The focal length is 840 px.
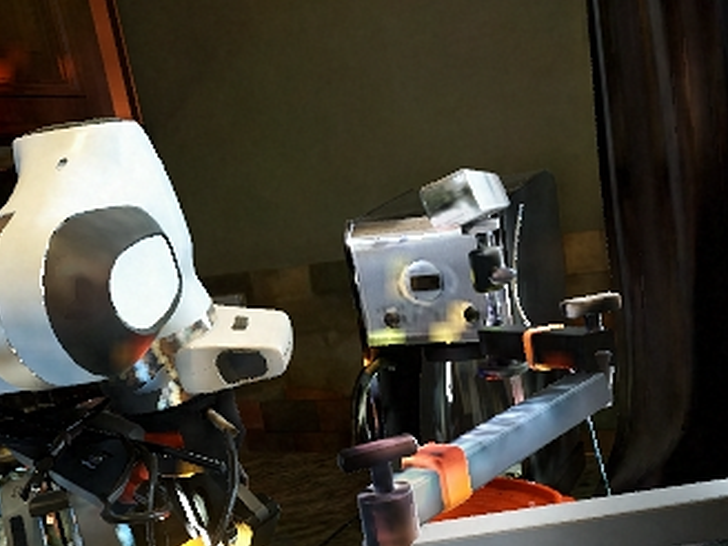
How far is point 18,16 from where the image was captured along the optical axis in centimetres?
110.0

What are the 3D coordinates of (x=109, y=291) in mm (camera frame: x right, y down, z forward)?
(-127, 10, 426)

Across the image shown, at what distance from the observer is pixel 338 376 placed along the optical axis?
1.213m

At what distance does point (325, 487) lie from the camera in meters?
1.106

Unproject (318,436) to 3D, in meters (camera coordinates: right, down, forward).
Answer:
(-0.069, 0.248, 1.249)

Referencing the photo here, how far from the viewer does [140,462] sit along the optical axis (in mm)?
476

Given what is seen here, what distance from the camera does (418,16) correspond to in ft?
3.511

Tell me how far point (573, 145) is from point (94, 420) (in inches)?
26.73

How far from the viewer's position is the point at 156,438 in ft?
1.790

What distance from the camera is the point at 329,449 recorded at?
4.081ft

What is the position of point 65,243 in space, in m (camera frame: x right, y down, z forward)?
(-0.146, -0.013, 0.422)

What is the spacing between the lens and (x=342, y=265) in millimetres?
1176

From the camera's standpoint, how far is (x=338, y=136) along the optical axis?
1151mm

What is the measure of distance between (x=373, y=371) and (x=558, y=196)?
0.321 meters

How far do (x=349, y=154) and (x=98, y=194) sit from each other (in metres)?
0.700

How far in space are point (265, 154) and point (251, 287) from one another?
194 mm
